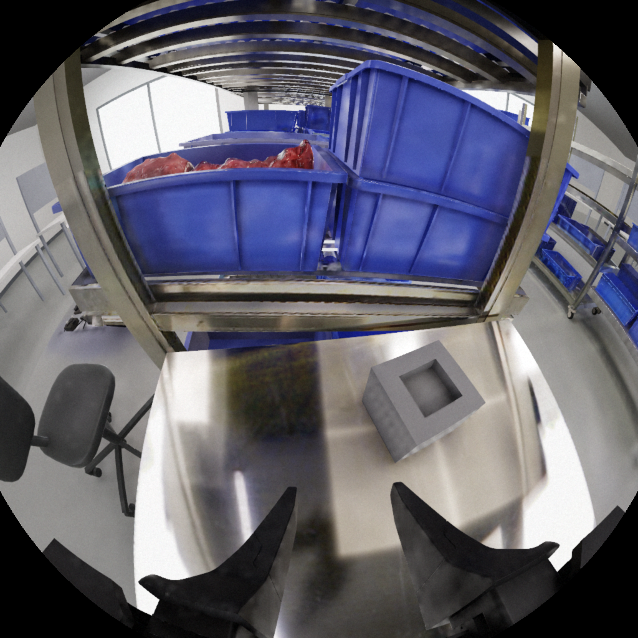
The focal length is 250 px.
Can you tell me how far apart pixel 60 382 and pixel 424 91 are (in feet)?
4.40

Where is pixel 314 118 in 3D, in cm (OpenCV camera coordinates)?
(-3.0, -128.2, 123.4)

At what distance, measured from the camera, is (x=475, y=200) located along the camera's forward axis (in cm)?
33.1

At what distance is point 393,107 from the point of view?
229 millimetres

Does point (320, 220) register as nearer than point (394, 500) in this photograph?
No

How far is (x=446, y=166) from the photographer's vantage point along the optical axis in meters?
0.29

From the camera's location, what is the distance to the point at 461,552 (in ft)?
0.15

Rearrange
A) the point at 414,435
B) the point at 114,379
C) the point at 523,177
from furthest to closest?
the point at 114,379
the point at 523,177
the point at 414,435

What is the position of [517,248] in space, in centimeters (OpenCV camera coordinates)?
(33.7, -11.9, 31.8)

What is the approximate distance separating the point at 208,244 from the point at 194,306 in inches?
3.90

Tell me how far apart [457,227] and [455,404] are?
316 mm

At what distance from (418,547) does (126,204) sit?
0.46 metres

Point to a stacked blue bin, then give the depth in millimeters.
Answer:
[430,151], 275 millimeters

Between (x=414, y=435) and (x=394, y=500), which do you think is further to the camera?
(x=414, y=435)

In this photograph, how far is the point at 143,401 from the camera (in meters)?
1.08

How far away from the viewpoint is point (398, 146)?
10.65 inches

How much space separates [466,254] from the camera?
41.9 centimetres

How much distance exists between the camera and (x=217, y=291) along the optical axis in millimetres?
360
